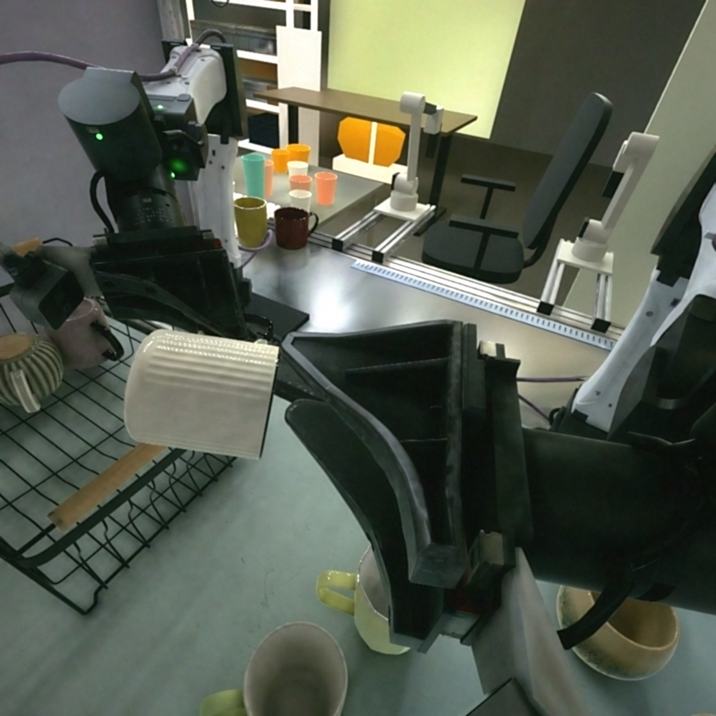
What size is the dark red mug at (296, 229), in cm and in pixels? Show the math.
Real size ≈ 11.7 cm
Opposite edges: (296, 207), (296, 250)
Size in the image = 250 - 207 = 43 px
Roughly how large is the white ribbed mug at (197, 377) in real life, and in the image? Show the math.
Real size ≈ 9.6 cm
Opposite edges: (130, 368), (274, 389)
Size in the image = √((274 - 130)² + (389 - 368)²) = 146 px
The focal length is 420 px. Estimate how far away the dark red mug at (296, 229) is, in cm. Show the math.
Depth = focal length · real size / size in the image = 420 · 11.7 / 43 = 114.3 cm
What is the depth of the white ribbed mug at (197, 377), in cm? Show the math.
Depth = focal length · real size / size in the image = 420 · 9.6 / 146 = 27.6 cm
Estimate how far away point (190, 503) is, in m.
0.550
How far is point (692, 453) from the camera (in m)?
0.132
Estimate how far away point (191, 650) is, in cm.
42.9
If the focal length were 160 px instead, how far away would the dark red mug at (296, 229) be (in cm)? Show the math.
Depth = focal length · real size / size in the image = 160 · 11.7 / 43 = 43.5 cm
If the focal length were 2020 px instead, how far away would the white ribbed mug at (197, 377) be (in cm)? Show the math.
Depth = focal length · real size / size in the image = 2020 · 9.6 / 146 = 132.8 cm
